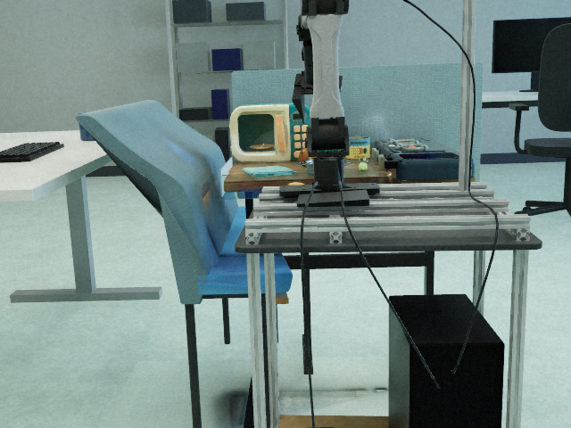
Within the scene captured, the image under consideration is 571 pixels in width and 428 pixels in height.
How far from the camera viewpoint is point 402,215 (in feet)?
4.289

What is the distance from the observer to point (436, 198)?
1.323 meters

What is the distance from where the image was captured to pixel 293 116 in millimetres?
1814

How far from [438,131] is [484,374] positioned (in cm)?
93.6

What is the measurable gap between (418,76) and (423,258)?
522 millimetres

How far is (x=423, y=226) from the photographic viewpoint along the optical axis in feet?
3.601

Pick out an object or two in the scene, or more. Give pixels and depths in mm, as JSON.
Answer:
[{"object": "dark blue toy stove", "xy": [403, 168], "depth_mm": 1476}, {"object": "keyboard", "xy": [33, 149], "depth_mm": 1931}]

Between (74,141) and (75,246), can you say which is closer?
(74,141)

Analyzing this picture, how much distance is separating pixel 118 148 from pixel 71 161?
1.145ft

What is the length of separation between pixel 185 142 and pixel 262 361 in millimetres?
931

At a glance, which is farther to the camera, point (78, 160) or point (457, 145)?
point (457, 145)

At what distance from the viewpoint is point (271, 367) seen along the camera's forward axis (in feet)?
4.874

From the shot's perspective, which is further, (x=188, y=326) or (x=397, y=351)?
(x=188, y=326)

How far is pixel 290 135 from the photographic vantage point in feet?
5.993

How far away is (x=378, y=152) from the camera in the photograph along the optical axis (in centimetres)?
171.7

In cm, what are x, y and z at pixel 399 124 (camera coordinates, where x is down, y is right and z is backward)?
(-25.7, 32.6, -193.2)

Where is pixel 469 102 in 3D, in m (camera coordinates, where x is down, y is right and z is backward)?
(-0.210, 0.348, -1.281)

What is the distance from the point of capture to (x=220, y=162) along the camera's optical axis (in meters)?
2.129
